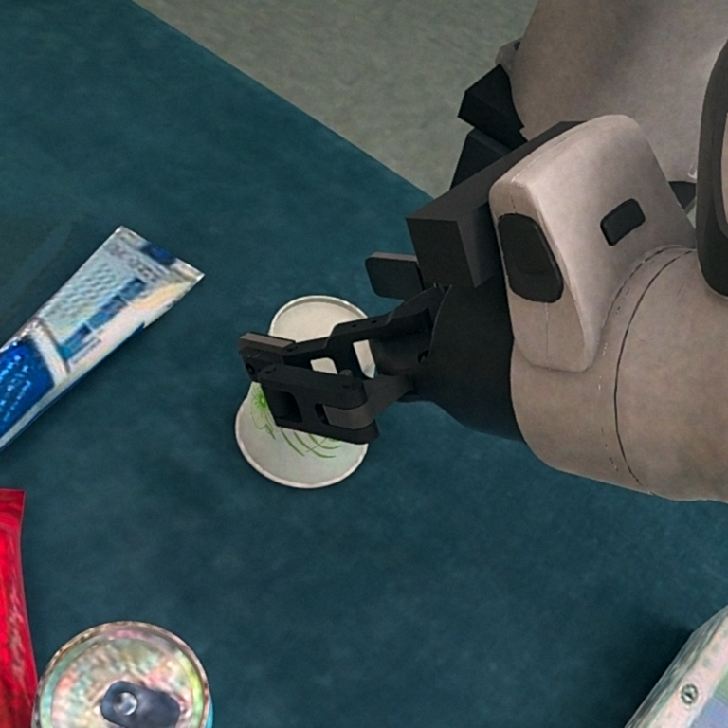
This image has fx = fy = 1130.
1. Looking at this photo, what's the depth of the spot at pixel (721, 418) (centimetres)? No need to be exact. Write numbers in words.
Thirty-four centimetres
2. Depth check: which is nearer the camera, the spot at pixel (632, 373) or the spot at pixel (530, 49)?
The spot at pixel (632, 373)
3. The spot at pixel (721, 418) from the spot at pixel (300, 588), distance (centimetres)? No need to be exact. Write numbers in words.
Twenty-seven centimetres
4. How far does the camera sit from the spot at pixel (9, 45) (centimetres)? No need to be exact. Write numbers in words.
Seventy-six centimetres
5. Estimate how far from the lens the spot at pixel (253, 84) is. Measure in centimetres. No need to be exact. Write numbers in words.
Seventy-eight centimetres
